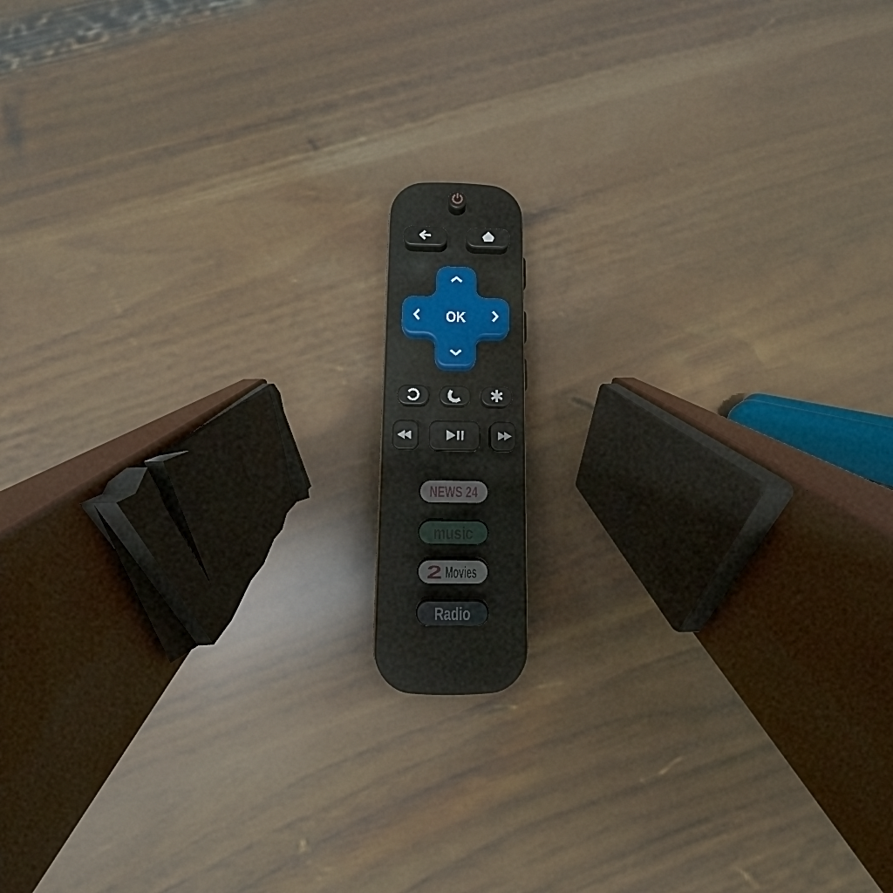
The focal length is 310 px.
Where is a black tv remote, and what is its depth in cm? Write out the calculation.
Position in the image: (449, 473)
Opposite edges: (450, 182), (450, 695)
Apparent size = 695 - 182 = 513 px
Physical size ≈ 13.6 cm
Depth = focal length · physical size / apparent size = 310 · 13.6 / 513 = 8.2 cm
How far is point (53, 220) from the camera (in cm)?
10.4
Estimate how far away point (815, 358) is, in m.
0.107
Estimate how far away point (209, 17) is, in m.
0.114
